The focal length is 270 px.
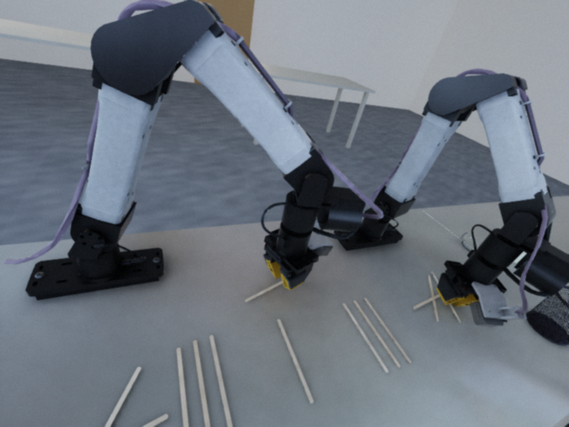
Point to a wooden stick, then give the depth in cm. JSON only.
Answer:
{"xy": [370, 347], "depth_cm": 48.5}

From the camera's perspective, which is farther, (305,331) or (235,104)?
(305,331)

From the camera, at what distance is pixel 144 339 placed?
1.379ft

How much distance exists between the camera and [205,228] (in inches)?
25.85

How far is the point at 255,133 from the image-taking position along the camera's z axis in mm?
340

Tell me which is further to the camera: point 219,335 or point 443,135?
point 443,135

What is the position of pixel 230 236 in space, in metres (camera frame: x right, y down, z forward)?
(-0.130, 0.057, 0.651)

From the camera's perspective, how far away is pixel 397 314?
22.05 inches

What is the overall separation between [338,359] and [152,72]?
0.489m

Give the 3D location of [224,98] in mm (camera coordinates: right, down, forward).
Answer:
(-70, -133, 312)

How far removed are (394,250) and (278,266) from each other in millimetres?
375

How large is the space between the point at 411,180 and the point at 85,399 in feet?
2.195

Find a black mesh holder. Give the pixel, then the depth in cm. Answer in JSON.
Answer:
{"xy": [541, 326], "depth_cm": 58.9}

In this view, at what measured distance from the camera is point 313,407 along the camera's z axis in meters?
0.392

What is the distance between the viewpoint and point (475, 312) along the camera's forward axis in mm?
509

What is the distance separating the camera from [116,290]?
47.9 centimetres

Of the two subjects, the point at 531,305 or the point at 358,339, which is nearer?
the point at 358,339

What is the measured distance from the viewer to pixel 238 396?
1.258 ft

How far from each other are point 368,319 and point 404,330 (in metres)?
0.073
